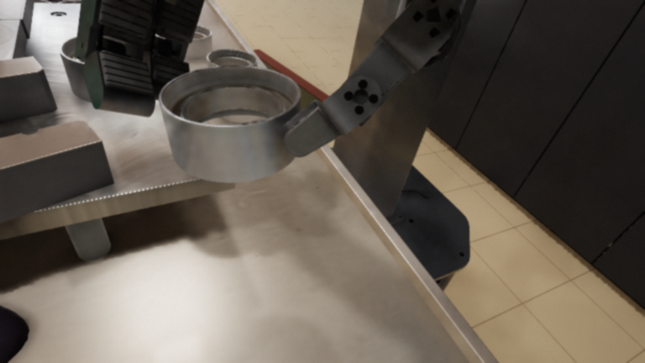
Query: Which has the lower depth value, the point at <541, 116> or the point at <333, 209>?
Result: The point at <333, 209> is closest.
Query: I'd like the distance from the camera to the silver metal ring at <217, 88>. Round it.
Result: Around 20 cm.
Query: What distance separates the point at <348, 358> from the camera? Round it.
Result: About 24 cm.
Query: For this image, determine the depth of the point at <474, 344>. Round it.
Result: The camera is 25 cm from the point at <474, 344>.
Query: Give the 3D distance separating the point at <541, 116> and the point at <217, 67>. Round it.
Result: Just about 163 cm.
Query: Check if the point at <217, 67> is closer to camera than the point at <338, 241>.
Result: yes
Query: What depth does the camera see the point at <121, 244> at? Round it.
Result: It's 28 cm away.
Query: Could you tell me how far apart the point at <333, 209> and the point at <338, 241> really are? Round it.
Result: Around 4 cm, point to point.
